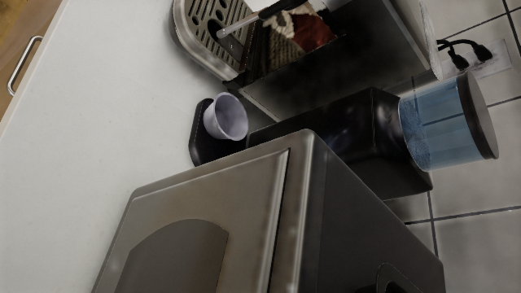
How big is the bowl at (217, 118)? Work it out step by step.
Physical span ≈ 7.2 cm
Opposite edges: (225, 92), (225, 139)
Span in pixels = 139 - 92 = 47 px
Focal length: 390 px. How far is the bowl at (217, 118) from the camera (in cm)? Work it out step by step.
Distance = focal length × physical span / span in pixels = 390 × 7.2 / 47 = 59.7 cm
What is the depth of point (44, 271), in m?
0.38
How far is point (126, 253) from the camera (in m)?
0.37
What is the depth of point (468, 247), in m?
0.64
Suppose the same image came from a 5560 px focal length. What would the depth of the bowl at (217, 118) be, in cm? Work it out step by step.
Distance = focal length × physical span / span in pixels = 5560 × 7.2 / 47 = 851.7 cm
